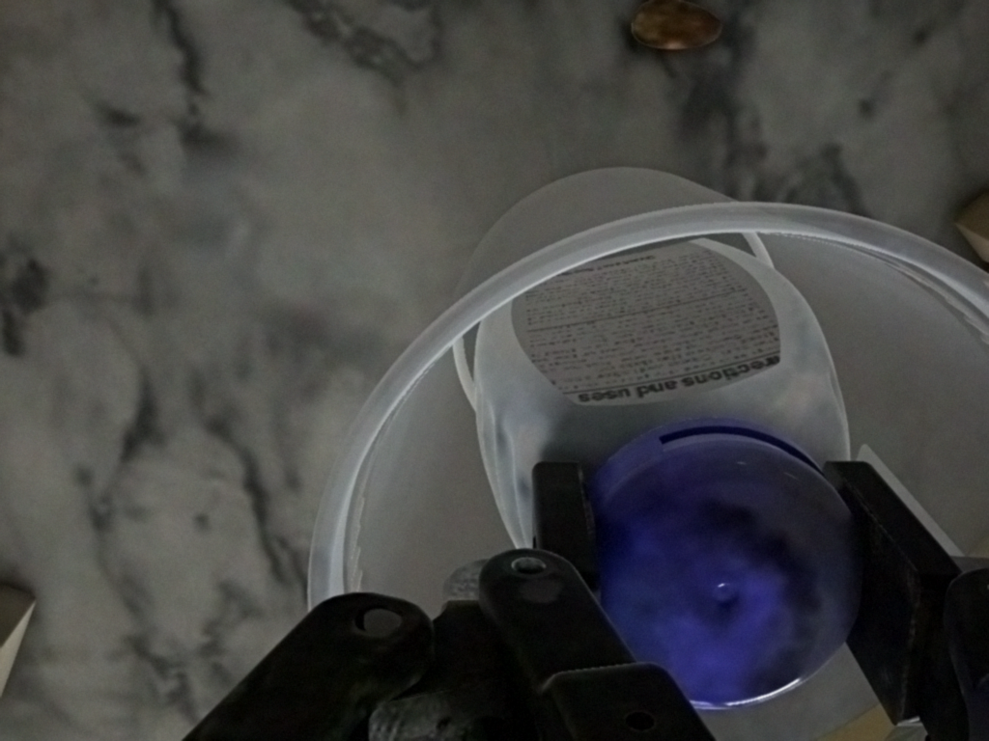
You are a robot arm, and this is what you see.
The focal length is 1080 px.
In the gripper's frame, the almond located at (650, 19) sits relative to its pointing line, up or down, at 0.072 metres up.
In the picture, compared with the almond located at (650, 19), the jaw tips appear lower.
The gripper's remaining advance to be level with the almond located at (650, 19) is 0.110 metres.
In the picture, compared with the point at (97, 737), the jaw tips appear higher.
